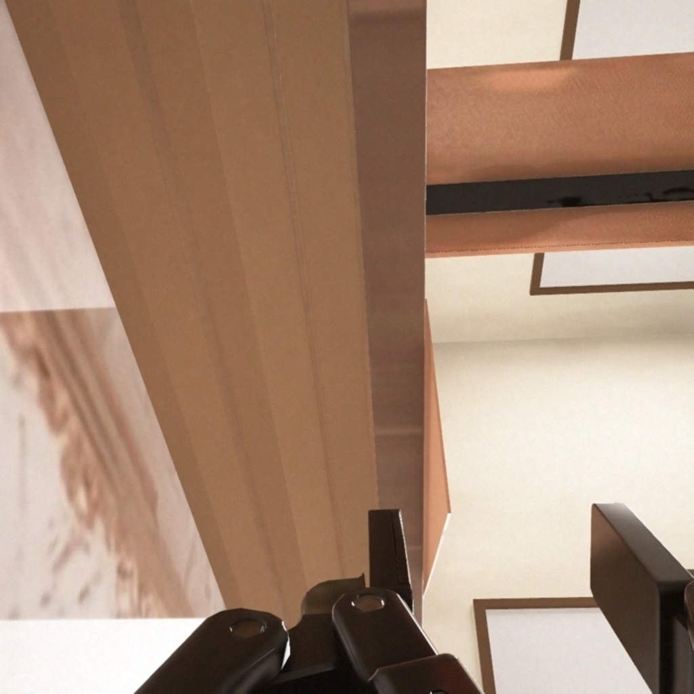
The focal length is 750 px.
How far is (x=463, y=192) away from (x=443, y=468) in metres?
0.580

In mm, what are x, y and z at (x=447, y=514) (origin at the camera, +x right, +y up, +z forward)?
(25, -41, 183)

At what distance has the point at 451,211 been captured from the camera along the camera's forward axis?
74.2 centimetres

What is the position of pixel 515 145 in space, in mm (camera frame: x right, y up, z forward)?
(165, 198, 733)

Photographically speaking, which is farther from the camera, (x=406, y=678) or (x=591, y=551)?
(x=591, y=551)

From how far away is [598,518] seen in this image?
0.155 metres

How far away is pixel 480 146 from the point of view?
0.735m

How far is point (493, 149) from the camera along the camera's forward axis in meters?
0.735

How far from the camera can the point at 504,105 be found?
2.375ft

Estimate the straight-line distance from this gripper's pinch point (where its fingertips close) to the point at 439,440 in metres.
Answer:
0.046

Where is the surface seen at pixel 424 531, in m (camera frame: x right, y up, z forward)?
(0.035, -0.083, 0.336)

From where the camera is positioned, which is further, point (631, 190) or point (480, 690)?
point (631, 190)

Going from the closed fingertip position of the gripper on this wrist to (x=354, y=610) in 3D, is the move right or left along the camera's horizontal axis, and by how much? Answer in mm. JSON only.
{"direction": "left", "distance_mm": 31}

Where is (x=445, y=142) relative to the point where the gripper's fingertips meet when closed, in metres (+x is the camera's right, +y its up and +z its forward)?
(0.065, 0.245, 0.573)

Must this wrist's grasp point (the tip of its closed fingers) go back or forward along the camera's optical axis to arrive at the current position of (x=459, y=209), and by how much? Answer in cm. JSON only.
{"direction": "forward", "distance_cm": 57.7}

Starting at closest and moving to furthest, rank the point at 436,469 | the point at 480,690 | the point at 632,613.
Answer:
the point at 480,690 < the point at 632,613 < the point at 436,469

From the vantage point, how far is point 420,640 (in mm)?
105

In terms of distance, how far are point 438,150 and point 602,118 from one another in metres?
0.160

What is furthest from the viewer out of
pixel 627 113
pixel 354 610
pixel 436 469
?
pixel 627 113

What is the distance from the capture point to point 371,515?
156mm

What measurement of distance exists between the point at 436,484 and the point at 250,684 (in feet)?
0.439

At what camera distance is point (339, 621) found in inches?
4.43

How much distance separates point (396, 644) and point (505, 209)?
67.5 cm

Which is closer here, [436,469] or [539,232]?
[436,469]

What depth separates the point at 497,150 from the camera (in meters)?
0.735

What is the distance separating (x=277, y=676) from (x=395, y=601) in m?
0.021

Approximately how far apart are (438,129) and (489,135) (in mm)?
50
